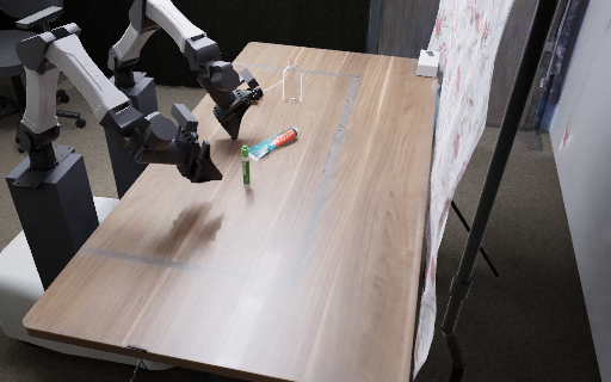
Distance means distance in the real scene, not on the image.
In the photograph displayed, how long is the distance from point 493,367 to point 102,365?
138.7cm

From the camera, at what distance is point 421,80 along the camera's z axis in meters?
1.992

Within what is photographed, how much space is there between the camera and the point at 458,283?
82.0 centimetres

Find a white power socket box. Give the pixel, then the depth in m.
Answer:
(424, 66), 1.992 m

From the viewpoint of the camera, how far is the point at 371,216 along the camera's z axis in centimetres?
137.4

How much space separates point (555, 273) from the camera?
2.461 meters

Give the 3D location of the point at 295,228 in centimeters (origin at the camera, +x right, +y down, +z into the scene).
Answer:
(-2.3, 8.6, 133.3)

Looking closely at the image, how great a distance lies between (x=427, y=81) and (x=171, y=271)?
46.26 inches

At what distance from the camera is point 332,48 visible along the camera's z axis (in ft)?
11.261

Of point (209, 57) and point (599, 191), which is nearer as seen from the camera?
point (209, 57)

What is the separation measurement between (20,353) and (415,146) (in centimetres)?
157.2

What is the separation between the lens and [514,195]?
2.920 meters

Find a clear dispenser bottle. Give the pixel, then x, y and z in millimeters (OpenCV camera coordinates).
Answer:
[291,75], at (-42, -350, 1763)

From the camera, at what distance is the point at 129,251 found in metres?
1.261

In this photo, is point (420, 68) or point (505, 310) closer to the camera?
point (420, 68)

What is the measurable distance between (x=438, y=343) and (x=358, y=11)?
194.8 cm

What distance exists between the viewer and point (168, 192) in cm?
143.8

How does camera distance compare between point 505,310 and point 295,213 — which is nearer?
point 295,213

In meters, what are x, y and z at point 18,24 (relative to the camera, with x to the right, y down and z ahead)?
(-1.401, -0.813, 2.830)
